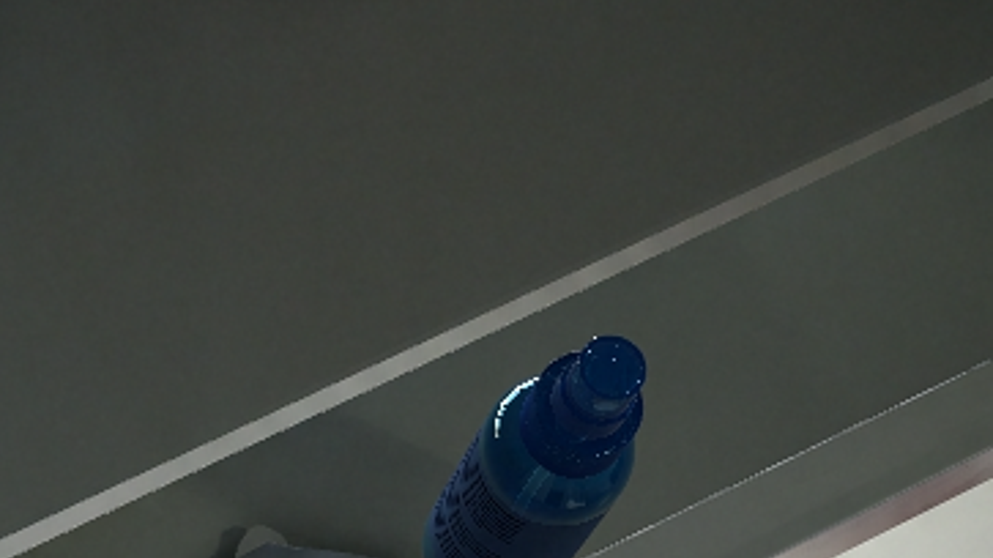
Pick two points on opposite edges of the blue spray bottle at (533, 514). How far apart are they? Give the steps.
Actual size ≈ 3.1 cm
Edge pixels: (459, 465), (582, 546)
Size in the image = sqrt((582 - 459)^2 + (546 - 465)^2) = 147 px
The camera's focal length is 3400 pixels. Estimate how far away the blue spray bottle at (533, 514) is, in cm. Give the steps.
Depth = focal length * actual size / size in the image = 3400 * 3.1 / 147 = 71.7 cm
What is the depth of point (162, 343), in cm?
51.0
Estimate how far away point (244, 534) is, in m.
0.77
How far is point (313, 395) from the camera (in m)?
0.51
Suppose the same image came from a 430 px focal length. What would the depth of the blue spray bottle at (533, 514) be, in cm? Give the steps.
Depth = focal length * actual size / size in the image = 430 * 3.1 / 147 = 9.1 cm
